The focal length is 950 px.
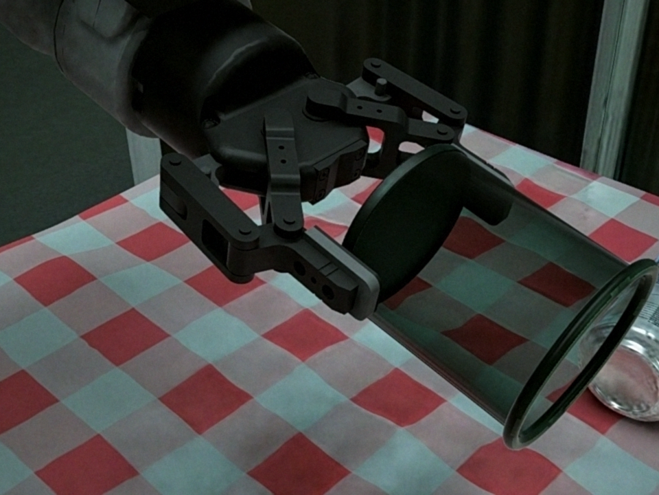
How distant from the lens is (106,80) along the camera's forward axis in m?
0.44

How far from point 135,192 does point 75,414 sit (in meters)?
0.25

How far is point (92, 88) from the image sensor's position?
453mm

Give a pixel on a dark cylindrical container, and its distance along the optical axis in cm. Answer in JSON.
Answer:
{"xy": [460, 281], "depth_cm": 35.0}

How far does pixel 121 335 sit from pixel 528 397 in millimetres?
346

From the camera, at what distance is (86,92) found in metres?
0.47

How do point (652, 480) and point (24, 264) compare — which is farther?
point (24, 264)

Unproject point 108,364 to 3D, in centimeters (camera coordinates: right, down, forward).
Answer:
(-13.6, 7.2, 58.9)

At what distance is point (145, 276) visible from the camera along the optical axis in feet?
2.17

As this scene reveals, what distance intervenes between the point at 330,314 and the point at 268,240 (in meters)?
0.26

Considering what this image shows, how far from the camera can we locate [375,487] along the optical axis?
19.81 inches

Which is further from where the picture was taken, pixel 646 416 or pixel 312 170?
pixel 646 416

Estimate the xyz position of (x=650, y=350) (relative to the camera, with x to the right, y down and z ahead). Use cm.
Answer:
(17.5, 5.6, 51.5)

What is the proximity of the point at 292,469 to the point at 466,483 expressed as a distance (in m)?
0.09

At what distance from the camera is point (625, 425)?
1.781ft

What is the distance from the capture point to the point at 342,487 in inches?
19.81

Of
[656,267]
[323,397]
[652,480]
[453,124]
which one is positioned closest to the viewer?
[656,267]

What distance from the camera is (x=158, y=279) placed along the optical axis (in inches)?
25.86
